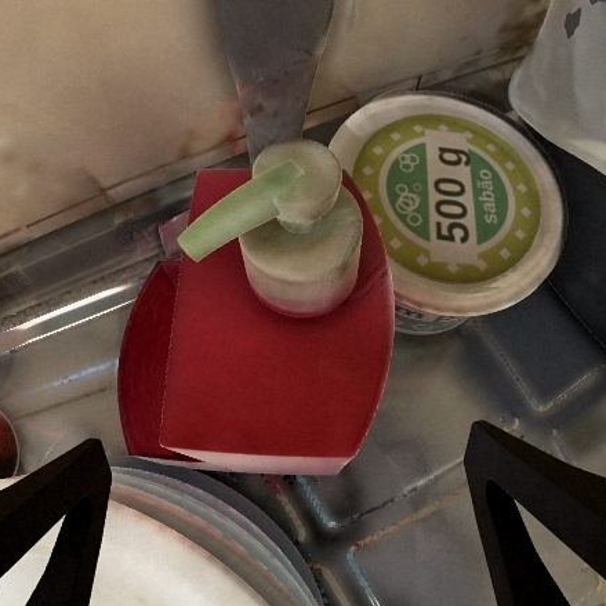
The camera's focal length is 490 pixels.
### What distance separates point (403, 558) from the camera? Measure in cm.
24.4 centimetres

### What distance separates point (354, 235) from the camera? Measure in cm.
12.1 centimetres

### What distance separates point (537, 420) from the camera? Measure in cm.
27.0 centimetres

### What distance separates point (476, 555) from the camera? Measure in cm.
24.4 centimetres

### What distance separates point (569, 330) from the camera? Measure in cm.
28.8 centimetres

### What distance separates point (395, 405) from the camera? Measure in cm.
27.3 centimetres

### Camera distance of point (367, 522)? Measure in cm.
25.3 centimetres

